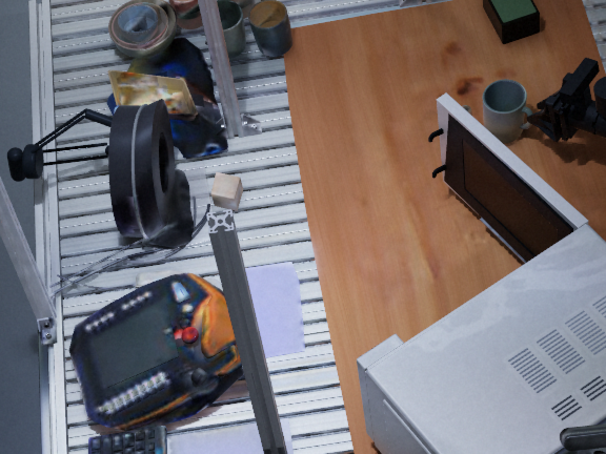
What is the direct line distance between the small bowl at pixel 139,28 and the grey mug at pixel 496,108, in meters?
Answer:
About 0.74m
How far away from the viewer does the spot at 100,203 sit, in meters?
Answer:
About 3.49m
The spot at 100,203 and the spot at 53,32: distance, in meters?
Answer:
About 0.45m
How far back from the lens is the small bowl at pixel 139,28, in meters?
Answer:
About 3.70m
